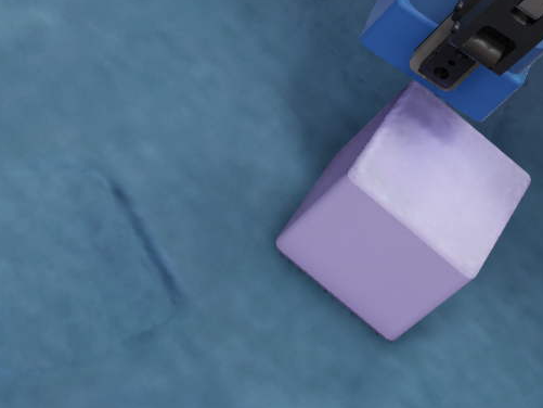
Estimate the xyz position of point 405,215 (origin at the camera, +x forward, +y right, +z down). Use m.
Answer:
(0.799, 0.057, 0.005)

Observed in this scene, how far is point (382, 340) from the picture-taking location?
0.855m

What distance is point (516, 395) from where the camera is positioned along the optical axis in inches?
34.55

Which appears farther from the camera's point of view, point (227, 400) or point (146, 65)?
point (146, 65)

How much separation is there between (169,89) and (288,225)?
0.275 ft

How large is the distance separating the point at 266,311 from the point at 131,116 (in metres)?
0.106

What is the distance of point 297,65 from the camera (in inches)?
35.77

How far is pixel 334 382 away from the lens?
0.832 m

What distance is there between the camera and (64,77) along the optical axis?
840 millimetres

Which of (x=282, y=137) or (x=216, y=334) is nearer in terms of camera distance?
(x=216, y=334)

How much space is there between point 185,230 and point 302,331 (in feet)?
0.223

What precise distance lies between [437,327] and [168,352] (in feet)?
0.463

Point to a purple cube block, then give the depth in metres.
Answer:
(399, 220), 0.800 metres

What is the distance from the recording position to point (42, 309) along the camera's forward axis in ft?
2.558

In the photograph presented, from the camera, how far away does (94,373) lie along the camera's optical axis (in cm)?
77.7

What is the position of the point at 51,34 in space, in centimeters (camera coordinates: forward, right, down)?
(84.8, -9.8, -7.6)

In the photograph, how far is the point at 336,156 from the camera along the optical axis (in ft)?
2.888
